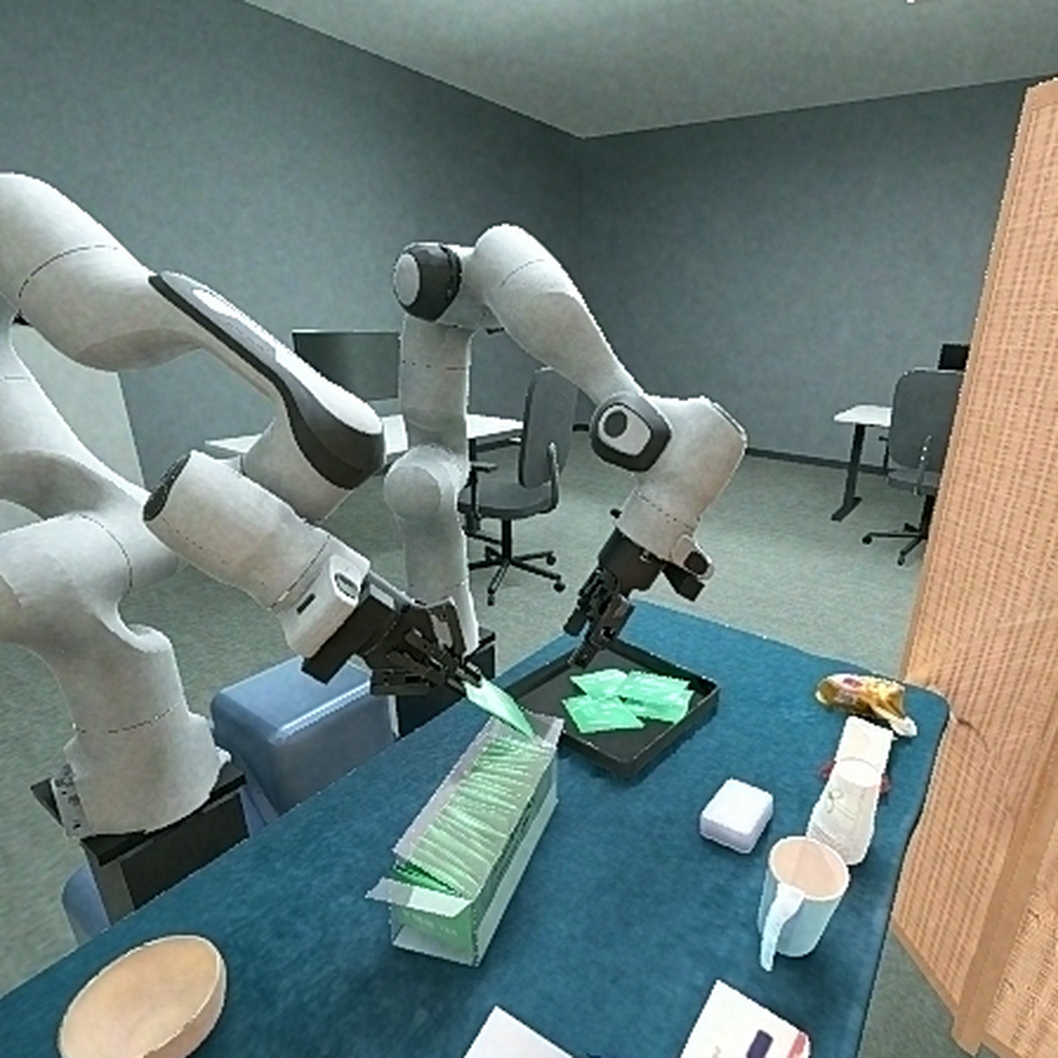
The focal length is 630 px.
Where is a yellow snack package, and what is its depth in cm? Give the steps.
Pixel: (830, 689)
Endpoints: (817, 687), (902, 702)
Size in pixels = √((902 - 817)² + (702 - 687)²) = 86 px
Actual size ≈ 13.7 cm
Distance = focal length · actual size / size in pixels = 630 · 13.7 / 86 = 100.4 cm
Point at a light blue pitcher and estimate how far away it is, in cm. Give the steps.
Pixel: (788, 891)
Endpoints: (761, 898), (831, 912)
Size in pixels = √((831 - 761)² + (912 - 898)²) = 71 px
Actual size ≈ 7.3 cm
Distance = focal length · actual size / size in pixels = 630 · 7.3 / 71 = 64.8 cm
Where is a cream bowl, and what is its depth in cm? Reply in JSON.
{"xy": [130, 1035], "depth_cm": 56.1}
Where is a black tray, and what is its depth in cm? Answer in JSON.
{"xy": [536, 696], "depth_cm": 107.6}
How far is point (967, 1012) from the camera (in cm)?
122.7
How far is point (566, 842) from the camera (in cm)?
78.6
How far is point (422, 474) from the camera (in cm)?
98.6
